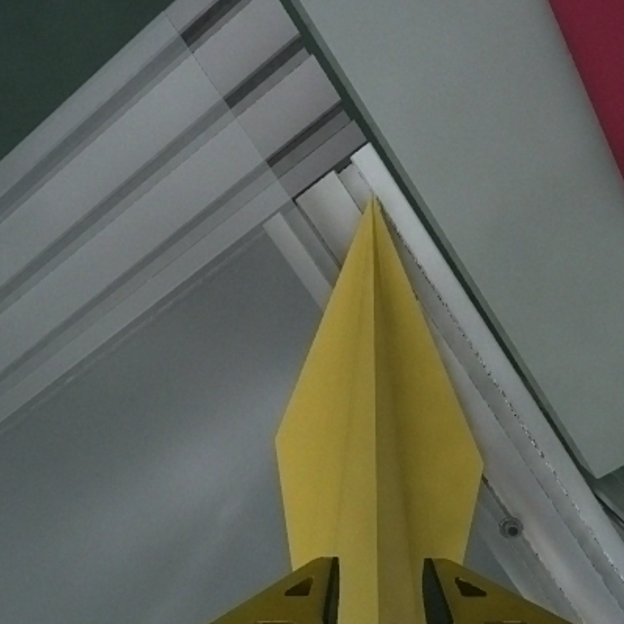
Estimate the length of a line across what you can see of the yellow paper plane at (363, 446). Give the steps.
Real size ~ 9.6 cm
Endpoints: (277, 458), (470, 432)
Size in the image = sqrt((470 - 277)**2 + (458 - 432)**2) = 195 px
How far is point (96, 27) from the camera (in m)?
0.83
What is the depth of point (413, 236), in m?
0.17
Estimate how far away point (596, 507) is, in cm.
19.0
